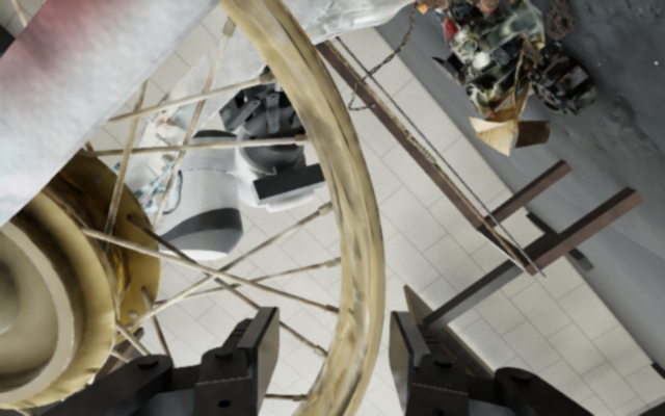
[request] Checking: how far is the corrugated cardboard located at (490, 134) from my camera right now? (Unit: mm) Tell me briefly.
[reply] Approximately 543 mm.
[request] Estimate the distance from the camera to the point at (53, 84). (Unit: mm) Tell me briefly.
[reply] Roughly 93 mm.
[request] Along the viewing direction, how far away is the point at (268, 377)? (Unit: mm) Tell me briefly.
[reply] Roughly 132 mm.
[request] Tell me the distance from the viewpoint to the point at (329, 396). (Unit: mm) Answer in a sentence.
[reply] I'd say 192 mm.
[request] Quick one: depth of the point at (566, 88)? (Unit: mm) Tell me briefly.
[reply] Estimated at 433 mm.
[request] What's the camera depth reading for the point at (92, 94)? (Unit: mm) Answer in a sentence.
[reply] It's roughly 94 mm from the lens.
